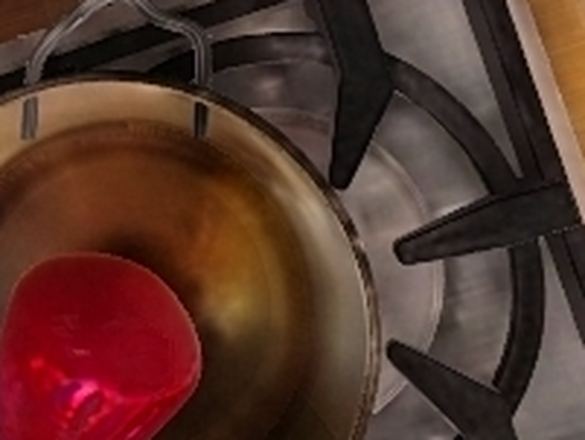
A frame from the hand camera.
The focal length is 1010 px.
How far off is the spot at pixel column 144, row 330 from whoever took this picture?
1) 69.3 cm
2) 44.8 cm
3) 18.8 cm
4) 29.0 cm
3
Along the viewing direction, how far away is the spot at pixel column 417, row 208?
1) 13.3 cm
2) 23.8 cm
2
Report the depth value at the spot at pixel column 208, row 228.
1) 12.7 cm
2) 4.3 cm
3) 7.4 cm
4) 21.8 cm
4
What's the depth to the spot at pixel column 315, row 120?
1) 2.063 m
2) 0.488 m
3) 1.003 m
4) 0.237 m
4
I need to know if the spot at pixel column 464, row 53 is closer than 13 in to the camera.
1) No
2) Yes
2
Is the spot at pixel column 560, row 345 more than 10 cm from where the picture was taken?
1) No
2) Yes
2
